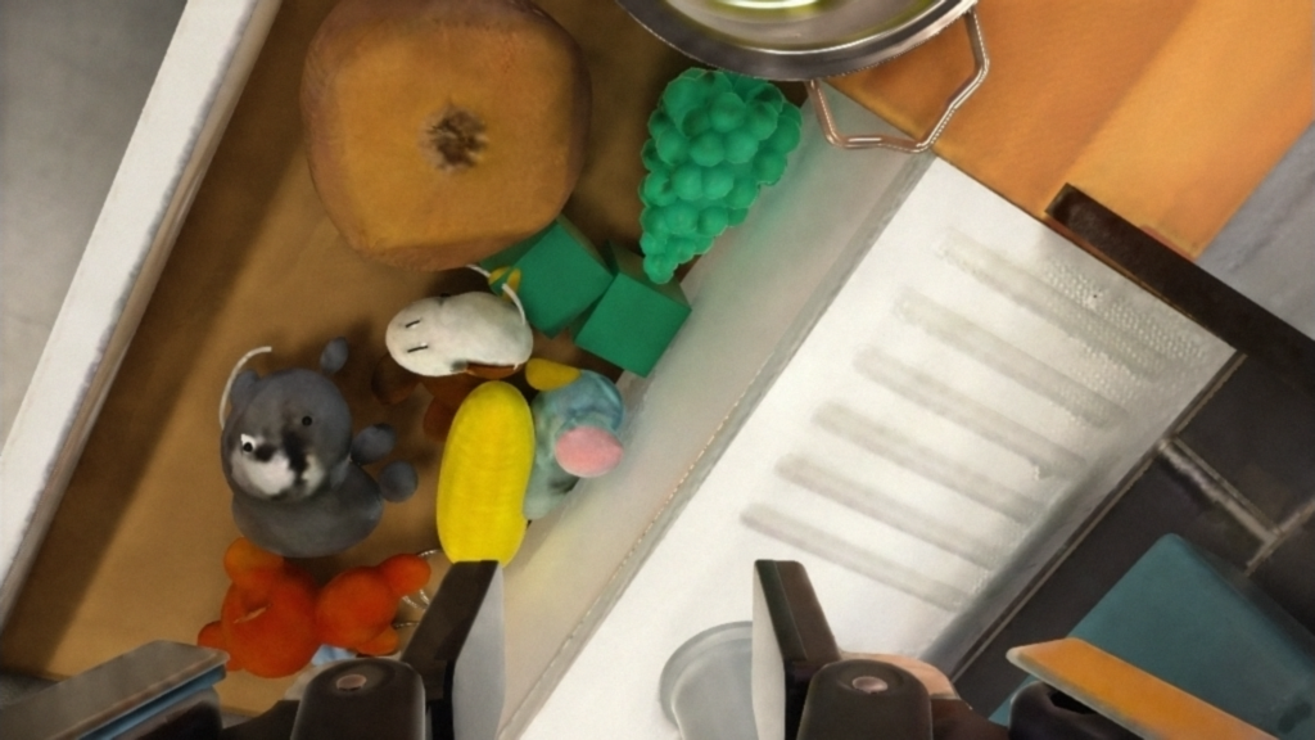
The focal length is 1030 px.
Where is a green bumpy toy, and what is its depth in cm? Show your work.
Pixel: (692, 183)
Edges: (648, 129), (748, 212)
Span in the image = sqrt((748 - 648)**2 + (212 - 129)**2) = 130 px
Physical span ~ 4.1 cm
Depth = focal length * physical span / span in the image = 1030 * 4.1 / 130 = 32.5 cm
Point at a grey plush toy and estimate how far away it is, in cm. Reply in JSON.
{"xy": [297, 477], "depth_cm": 30.8}
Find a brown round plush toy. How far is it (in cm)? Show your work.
Pixel: (474, 118)
Edges: (303, 136), (589, 136)
Span in the image = 589 - 303 = 286 px
Physical span ~ 7.4 cm
Depth = focal length * physical span / span in the image = 1030 * 7.4 / 286 = 26.7 cm
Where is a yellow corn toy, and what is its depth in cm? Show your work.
Pixel: (492, 526)
Edges: (440, 468), (528, 476)
Span in the image = sqrt((528 - 440)**2 + (476 - 468)**2) = 88 px
Physical span ~ 3.1 cm
Depth = focal length * physical span / span in the image = 1030 * 3.1 / 88 = 36.3 cm
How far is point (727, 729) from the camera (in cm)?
28.3
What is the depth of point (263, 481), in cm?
30.7
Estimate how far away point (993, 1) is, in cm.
23.2
